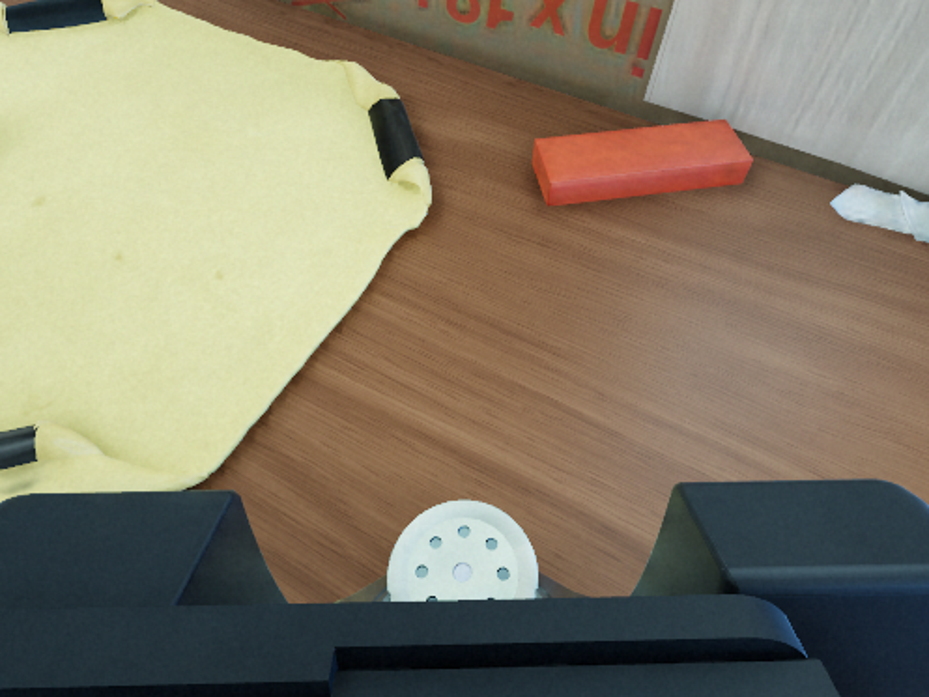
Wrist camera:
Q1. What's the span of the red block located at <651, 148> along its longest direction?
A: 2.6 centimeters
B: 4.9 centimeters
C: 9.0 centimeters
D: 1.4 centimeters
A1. C

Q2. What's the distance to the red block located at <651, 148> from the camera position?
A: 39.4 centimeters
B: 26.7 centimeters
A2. B

